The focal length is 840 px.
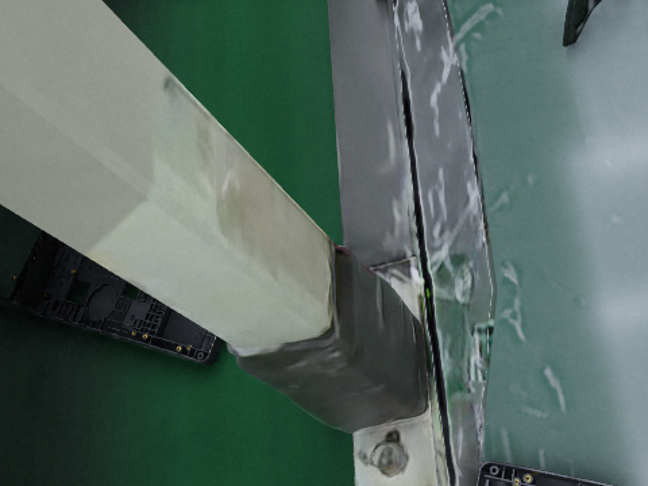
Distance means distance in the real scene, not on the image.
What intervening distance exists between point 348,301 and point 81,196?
13.9 centimetres

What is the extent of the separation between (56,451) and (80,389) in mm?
37

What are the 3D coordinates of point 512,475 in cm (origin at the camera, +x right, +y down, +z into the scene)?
(8.1, 10.0, 36.1)

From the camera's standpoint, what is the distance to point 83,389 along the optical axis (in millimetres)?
488

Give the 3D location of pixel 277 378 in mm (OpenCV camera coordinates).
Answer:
(-18, 53, 325)

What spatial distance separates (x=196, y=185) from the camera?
0.23 m

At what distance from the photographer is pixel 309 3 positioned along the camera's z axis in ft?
1.77

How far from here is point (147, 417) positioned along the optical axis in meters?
0.46

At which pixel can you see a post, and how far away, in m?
[176,234], 0.226 m

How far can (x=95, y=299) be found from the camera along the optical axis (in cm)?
50.7

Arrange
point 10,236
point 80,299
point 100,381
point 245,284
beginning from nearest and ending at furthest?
1. point 245,284
2. point 100,381
3. point 80,299
4. point 10,236

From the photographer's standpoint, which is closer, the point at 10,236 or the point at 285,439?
the point at 285,439

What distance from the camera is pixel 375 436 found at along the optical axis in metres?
0.40

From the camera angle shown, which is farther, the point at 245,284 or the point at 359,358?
the point at 359,358

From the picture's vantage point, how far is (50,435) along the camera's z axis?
0.48 metres

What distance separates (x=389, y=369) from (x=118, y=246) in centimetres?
15.2

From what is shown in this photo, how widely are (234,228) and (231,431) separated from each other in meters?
0.22

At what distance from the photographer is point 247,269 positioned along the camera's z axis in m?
0.25
